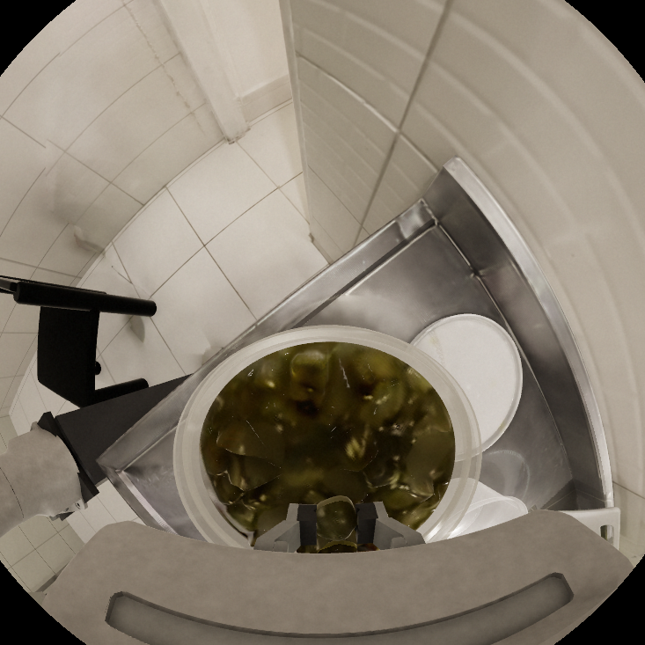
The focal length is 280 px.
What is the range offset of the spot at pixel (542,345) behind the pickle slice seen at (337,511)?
about 14.4 cm
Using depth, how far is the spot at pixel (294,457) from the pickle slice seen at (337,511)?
about 5.4 cm
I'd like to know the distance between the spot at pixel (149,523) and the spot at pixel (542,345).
about 60.8 cm
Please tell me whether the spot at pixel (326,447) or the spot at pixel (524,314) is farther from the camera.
the spot at pixel (524,314)
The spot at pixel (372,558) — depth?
about 7.2 cm
